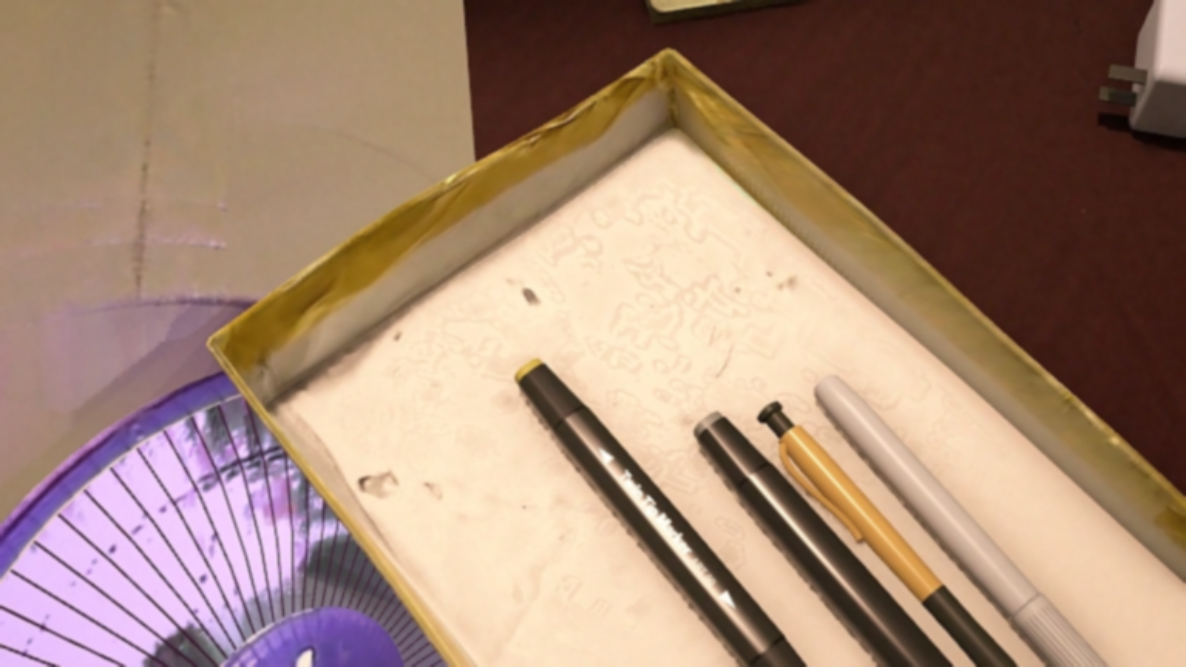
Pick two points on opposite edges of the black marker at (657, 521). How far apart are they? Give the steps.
Actual span ≈ 1.6 cm
Edges: (637, 538), (676, 506)
Span in the image = √((676 - 637)² + (538 - 506)²) = 50 px
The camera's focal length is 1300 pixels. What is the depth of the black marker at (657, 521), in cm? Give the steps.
Depth = focal length × actual span / span in the image = 1300 × 1.6 / 50 = 41.6 cm
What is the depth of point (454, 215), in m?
0.452
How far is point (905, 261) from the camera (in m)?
0.425
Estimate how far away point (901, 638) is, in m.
0.386
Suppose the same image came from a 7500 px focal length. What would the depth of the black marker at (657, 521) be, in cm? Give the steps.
Depth = focal length × actual span / span in the image = 7500 × 1.6 / 50 = 240.0 cm
